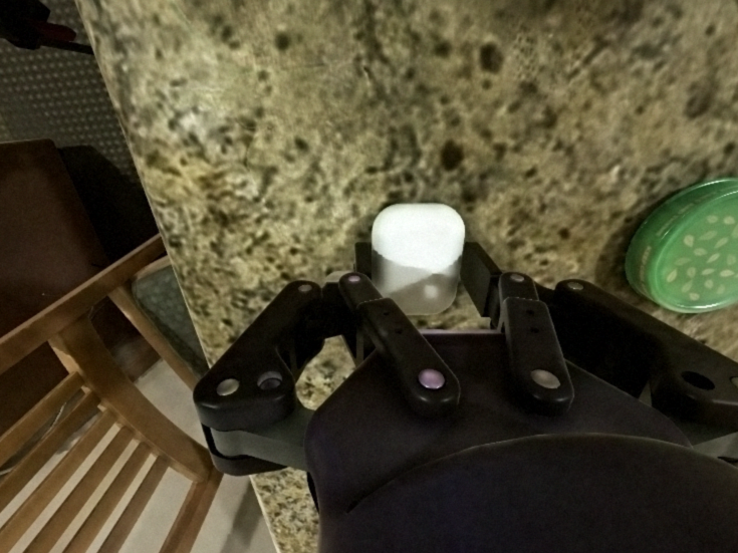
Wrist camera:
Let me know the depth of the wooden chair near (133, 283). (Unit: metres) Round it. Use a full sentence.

Seen from the camera, the wooden chair near (133, 283) lies at a depth of 0.61 m.

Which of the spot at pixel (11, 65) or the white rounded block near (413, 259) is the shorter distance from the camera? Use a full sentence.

In the comparison between the spot at pixel (11, 65) and the white rounded block near (413, 259), the closer to the camera is the white rounded block near (413, 259).

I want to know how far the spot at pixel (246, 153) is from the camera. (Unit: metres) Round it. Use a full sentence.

The camera is separated from the spot at pixel (246, 153) by 0.15 m.

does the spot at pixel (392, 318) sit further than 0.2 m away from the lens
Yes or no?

No

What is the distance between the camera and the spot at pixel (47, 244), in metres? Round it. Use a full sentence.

The camera depth at the spot at pixel (47, 244) is 0.88 m.

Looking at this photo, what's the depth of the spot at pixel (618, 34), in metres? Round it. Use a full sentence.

In this image, the depth of the spot at pixel (618, 34) is roughly 0.13 m.

